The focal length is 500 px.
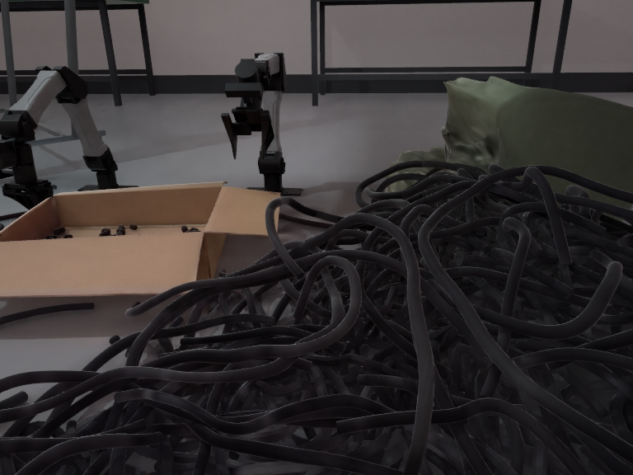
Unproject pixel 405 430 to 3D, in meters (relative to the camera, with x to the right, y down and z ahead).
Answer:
(0.108, 0.234, 0.610)

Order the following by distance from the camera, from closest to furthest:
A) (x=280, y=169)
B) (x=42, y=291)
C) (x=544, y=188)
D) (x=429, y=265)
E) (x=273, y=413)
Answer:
1. (x=273, y=413)
2. (x=429, y=265)
3. (x=544, y=188)
4. (x=42, y=291)
5. (x=280, y=169)

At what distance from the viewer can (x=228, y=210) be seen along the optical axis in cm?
119.0

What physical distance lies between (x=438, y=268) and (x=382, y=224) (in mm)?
138

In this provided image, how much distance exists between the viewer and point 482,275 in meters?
0.70

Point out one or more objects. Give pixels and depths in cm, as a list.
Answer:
- grey metal stand (6, 31): 266.1 cm

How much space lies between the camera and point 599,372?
61.4 cm

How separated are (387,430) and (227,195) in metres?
0.81

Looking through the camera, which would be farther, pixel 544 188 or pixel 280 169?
pixel 280 169

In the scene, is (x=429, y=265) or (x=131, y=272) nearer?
(x=429, y=265)

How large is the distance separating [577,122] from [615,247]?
0.50 m

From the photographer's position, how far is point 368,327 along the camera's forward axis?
2.477 ft

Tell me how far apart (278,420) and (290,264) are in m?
0.23

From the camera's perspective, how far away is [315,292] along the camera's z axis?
1.03 m

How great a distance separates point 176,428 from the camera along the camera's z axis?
661mm

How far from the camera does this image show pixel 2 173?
1.43m

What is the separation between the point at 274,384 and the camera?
2.512ft

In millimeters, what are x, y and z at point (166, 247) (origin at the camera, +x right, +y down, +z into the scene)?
(-306, 21, 1021)
